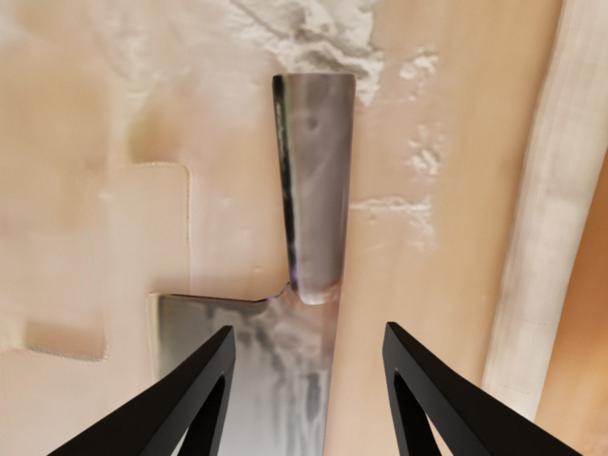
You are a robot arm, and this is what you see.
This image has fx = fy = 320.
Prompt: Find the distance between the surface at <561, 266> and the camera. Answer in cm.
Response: About 14.1 cm.

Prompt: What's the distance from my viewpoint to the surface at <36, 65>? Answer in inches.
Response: Maybe 5.7 in.

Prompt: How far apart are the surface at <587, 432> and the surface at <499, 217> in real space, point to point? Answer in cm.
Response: Straight line: 14.4 cm.

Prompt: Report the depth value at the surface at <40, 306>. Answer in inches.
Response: Roughly 6.7 in from the viewpoint.

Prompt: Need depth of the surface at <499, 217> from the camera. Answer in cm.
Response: Depth: 15.7 cm.

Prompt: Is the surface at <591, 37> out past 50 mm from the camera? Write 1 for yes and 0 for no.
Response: 1

